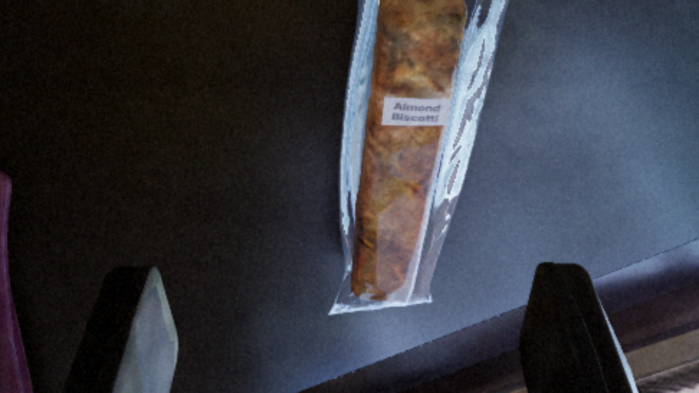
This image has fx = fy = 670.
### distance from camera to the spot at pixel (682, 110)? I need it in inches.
Approximately 9.2 inches

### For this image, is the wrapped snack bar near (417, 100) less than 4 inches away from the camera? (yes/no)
No

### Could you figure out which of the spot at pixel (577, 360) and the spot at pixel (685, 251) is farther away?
The spot at pixel (685, 251)

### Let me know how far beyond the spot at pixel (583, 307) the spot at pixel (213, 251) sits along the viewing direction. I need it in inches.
Approximately 7.1 inches

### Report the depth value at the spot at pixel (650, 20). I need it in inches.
Approximately 8.3 inches

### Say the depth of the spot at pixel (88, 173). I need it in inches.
Approximately 9.5 inches

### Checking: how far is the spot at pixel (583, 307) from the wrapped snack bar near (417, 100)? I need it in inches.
Approximately 4.6 inches

